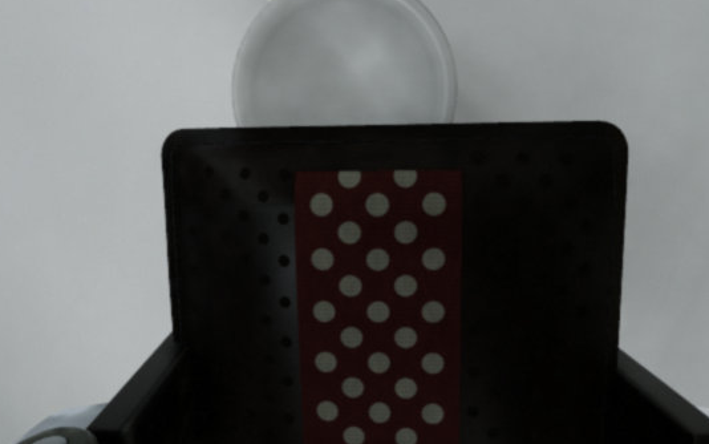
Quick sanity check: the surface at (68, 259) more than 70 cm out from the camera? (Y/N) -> N
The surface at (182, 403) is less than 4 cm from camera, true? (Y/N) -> N
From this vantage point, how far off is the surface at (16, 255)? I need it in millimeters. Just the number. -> 298
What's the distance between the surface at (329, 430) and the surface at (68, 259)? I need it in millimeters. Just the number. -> 284
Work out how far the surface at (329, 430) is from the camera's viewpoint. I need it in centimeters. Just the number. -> 8.6
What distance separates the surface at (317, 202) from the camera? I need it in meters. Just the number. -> 0.079
